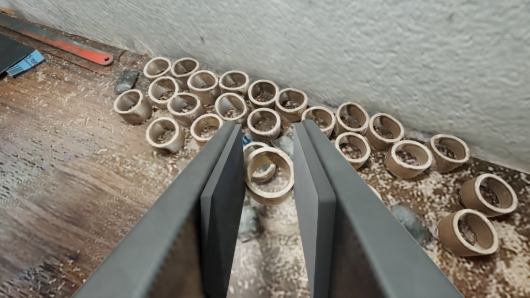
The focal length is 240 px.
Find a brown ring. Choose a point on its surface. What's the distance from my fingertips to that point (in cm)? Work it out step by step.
Where the fingertips would meet: at (269, 157), depth ~ 9.6 cm
Brown ring: at (256, 156), depth ~ 9.7 cm
Forward = object depth - fingertip depth = 9.7 - 9.6 = 0.1 cm
Right of the fingertips ~ -0.5 cm
Down from the fingertips ~ 0.0 cm
Straight-line distance = sqrt(forward**2 + right**2 + down**2) = sqrt(0.1**2 + (-0.5)**2 + 0.0**2) = 0.5 cm
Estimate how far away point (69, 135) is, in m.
0.17
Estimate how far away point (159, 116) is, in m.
0.17
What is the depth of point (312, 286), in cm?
5.3
